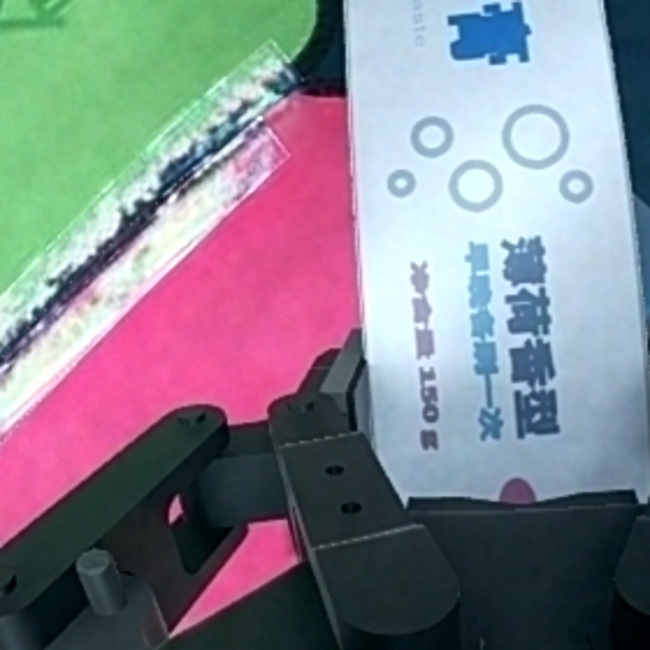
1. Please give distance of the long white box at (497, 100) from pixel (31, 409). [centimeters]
Close to 26.7 centimeters.
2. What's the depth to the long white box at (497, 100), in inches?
Approximately 5.0 inches.
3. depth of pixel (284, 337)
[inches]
Its depth is about 10.8 inches.
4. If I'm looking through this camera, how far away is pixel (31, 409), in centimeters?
It's 30.6 centimeters away.
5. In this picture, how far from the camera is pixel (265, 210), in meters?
Its depth is about 0.276 meters.
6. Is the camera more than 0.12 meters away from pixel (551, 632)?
No.
